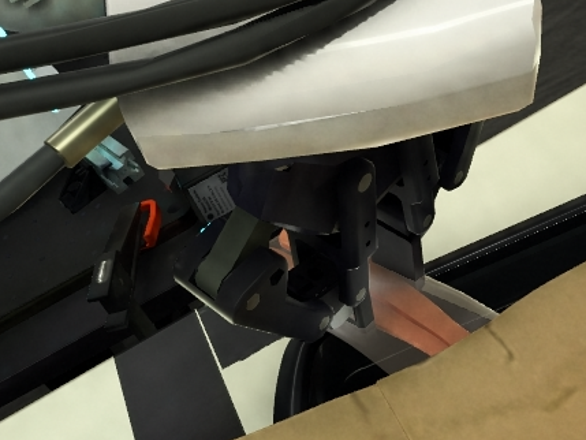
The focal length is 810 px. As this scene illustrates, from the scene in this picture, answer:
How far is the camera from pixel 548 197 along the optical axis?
398 mm

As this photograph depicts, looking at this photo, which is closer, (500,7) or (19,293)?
(500,7)

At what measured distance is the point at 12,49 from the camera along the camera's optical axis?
0.109 metres

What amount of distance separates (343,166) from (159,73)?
0.414 feet

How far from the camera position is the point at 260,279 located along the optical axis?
22.3cm

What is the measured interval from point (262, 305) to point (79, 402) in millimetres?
216

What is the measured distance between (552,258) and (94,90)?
27.6cm

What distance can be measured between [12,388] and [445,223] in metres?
0.301

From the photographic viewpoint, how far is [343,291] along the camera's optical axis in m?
0.272

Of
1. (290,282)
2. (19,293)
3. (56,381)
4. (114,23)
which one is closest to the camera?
(114,23)

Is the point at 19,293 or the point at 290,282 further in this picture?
the point at 19,293

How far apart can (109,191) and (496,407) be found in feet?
1.439

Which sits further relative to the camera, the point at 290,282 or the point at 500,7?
the point at 290,282

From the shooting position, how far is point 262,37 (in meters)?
0.110

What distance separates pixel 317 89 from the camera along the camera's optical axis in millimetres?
115

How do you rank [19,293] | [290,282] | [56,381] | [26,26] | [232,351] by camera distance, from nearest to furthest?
[290,282] < [232,351] < [19,293] < [56,381] < [26,26]

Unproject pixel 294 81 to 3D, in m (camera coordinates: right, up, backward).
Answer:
(0.000, 0.020, -0.115)

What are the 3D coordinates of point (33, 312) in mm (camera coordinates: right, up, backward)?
(-178, -63, -548)

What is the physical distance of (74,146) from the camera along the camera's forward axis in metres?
0.164

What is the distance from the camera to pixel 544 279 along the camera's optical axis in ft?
1.161

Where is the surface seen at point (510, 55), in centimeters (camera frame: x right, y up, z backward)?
(3.0, 2.3, -11.5)

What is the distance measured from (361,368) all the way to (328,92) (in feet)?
0.850

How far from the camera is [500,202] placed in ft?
1.332
